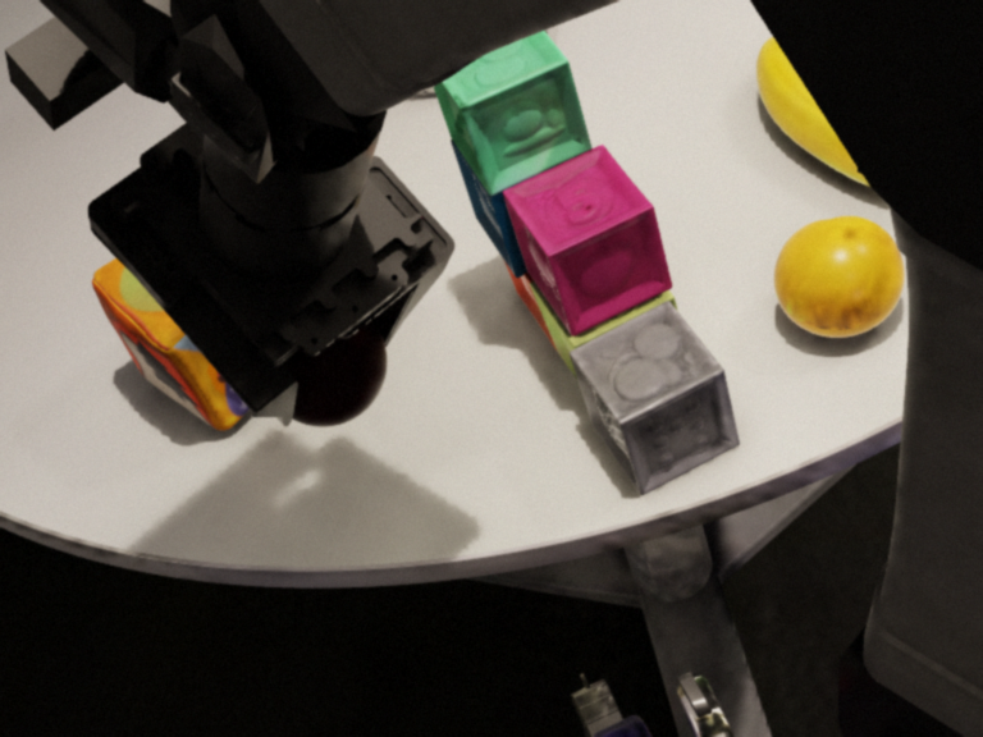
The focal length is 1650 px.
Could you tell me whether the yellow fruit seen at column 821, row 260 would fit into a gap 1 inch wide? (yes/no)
No.

